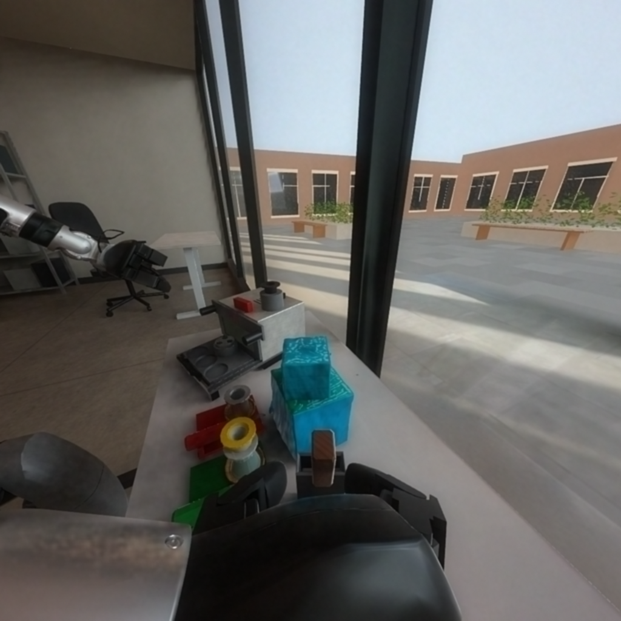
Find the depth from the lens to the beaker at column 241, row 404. 13.8 inches.
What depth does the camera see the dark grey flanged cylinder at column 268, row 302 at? 17.7 inches.
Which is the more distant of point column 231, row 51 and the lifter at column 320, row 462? Point column 231, row 51.
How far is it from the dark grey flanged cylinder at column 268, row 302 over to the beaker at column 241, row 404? 7.5 inches.
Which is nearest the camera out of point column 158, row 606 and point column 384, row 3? Point column 158, row 606.
